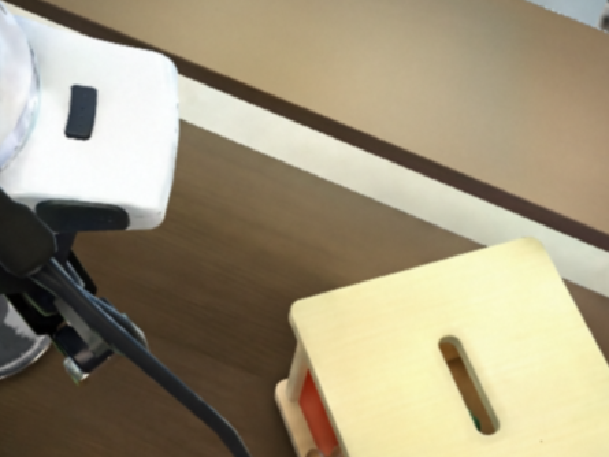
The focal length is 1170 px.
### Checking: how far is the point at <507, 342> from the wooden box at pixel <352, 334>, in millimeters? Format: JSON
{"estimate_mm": 83}

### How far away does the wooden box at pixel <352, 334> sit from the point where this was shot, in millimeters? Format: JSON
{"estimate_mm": 611}

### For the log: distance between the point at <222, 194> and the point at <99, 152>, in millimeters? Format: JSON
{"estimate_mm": 376}

